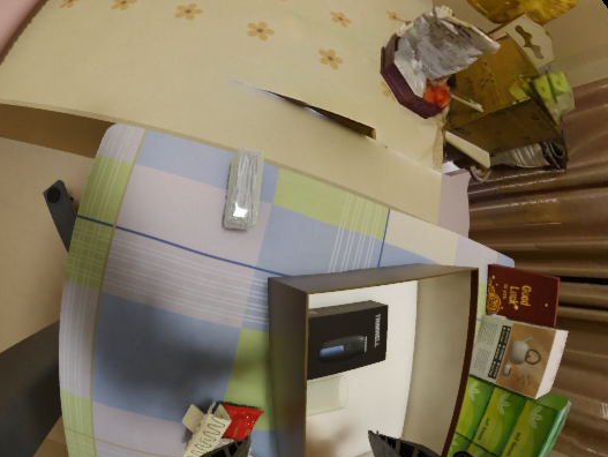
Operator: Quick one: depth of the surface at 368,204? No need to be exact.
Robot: 0.37 m
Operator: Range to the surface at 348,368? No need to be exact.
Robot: 0.30 m
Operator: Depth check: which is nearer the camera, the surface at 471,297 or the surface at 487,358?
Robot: The surface at 471,297
